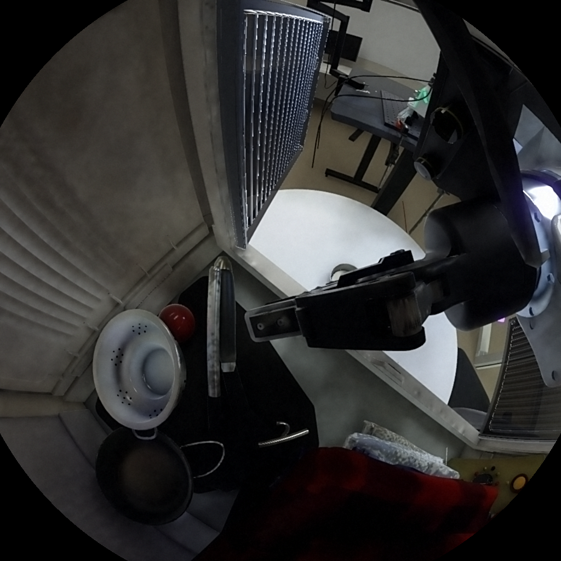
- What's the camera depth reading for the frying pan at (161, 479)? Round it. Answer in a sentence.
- The range from the camera to the frying pan at (161, 479) is 0.11 metres.
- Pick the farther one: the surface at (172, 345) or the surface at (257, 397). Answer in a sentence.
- Of the two, the surface at (172, 345) and the surface at (257, 397), the farther is the surface at (257, 397).
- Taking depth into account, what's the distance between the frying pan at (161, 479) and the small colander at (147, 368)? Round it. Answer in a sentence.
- A string stretched from the frying pan at (161, 479) to the small colander at (147, 368) would measure 0.11 metres.
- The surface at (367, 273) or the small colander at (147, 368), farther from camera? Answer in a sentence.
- Of the surface at (367, 273) and the small colander at (147, 368), the camera is farther from the small colander at (147, 368).
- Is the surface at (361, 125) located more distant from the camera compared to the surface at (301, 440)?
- Yes
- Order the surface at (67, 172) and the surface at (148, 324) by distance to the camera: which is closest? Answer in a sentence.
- Out of the surface at (67, 172) and the surface at (148, 324), closest to the camera is the surface at (67, 172).
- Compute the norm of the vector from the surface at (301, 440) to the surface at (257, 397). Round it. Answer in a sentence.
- The segment joining the surface at (301, 440) and the surface at (257, 397) has a length of 0.06 metres.
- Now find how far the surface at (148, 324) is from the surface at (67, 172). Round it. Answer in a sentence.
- Measured in 3D, the distance from the surface at (67, 172) to the surface at (148, 324) is 0.15 metres.
